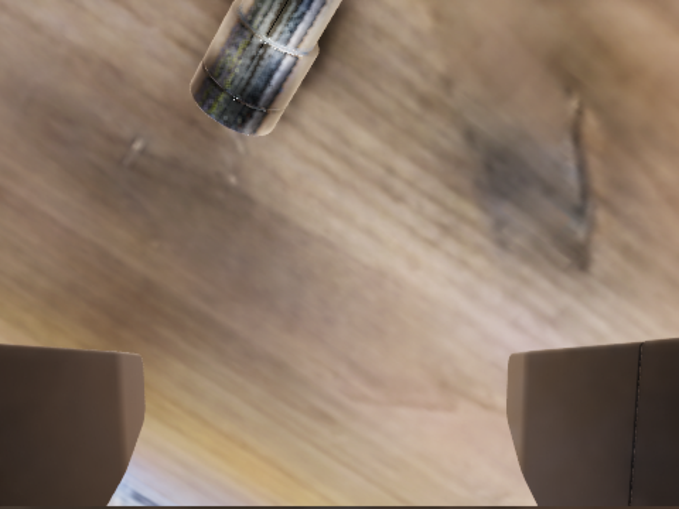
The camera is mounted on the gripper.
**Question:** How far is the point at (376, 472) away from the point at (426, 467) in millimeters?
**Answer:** 13 mm

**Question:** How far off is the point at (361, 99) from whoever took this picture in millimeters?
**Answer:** It's about 201 mm away.

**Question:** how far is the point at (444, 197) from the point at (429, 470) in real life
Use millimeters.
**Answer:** Roughly 78 mm in a straight line.

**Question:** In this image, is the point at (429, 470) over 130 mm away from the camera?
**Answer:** yep

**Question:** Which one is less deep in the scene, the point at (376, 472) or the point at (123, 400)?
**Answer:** It's the point at (123, 400).

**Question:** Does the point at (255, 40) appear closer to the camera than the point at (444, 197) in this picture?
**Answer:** yep

